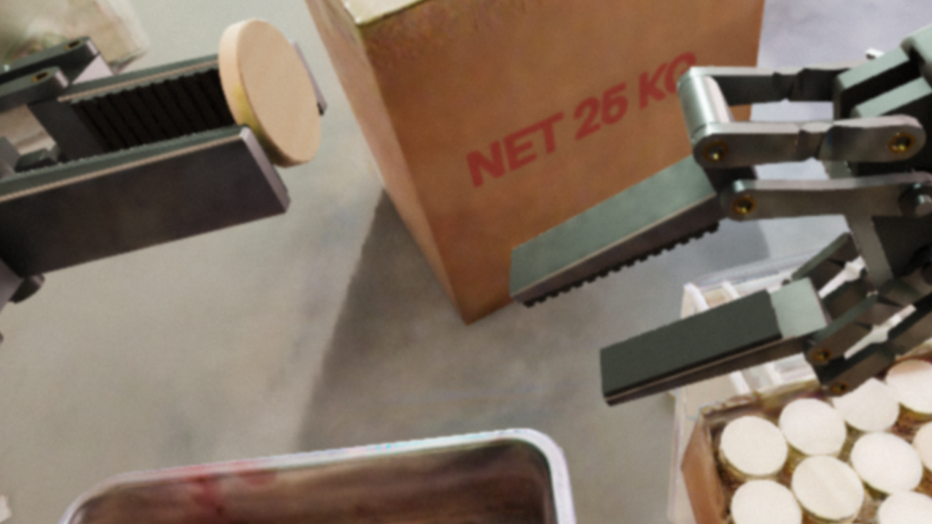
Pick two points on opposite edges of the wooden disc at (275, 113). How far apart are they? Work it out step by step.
Actual span ≈ 3.4 cm
Edge pixels: (245, 20), (293, 166)
Apparent span = sqrt((293 - 245)^2 + (166 - 20)^2) = 154 px
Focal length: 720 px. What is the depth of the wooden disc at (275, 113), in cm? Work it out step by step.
Depth = focal length * actual span / apparent span = 720 * 3.4 / 154 = 15.9 cm
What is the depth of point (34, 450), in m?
1.252
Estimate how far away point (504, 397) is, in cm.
119.5
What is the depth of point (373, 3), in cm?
83.7
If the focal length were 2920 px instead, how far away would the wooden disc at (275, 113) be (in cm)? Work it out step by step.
Depth = focal length * actual span / apparent span = 2920 * 3.4 / 154 = 64.5 cm
